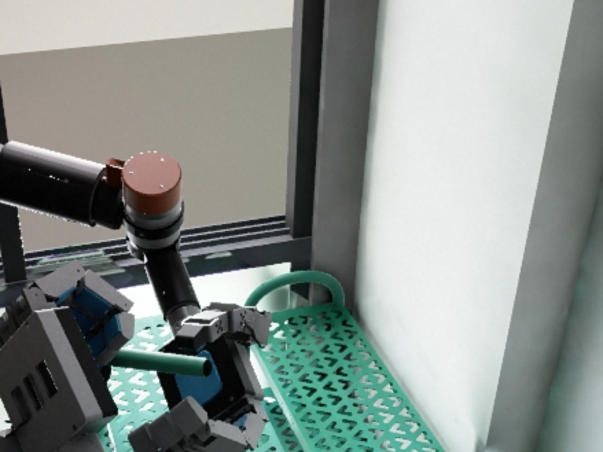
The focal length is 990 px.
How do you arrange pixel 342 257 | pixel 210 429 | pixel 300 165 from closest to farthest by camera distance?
pixel 210 429 < pixel 300 165 < pixel 342 257

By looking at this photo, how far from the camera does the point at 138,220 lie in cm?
115.0

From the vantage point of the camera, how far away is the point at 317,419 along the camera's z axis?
1.612 metres

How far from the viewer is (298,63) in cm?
165.6

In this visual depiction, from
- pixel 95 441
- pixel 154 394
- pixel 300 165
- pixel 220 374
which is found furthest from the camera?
pixel 300 165

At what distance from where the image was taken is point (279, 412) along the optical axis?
76.61 inches

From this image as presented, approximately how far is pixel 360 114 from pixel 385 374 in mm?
453

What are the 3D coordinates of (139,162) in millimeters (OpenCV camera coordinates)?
(-187, -73, 1134)

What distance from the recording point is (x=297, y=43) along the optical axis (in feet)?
5.408

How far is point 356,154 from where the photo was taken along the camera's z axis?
1.754 m

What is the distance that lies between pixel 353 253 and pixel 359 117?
0.283 m

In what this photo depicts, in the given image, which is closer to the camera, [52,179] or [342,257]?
[52,179]

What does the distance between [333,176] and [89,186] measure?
2.244 feet

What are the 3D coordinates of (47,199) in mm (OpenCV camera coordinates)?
(-301, -31, 1157)

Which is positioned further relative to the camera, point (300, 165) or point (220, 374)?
point (300, 165)

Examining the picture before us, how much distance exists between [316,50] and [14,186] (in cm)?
65.6

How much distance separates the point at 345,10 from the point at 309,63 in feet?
0.355

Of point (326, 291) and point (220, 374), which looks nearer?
point (220, 374)

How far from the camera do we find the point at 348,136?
5.673ft

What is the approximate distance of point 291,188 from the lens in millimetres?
1790

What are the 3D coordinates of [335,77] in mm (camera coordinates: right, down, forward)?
(57, -248, 1661)

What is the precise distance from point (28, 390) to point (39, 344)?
49 millimetres

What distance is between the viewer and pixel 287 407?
5.361ft
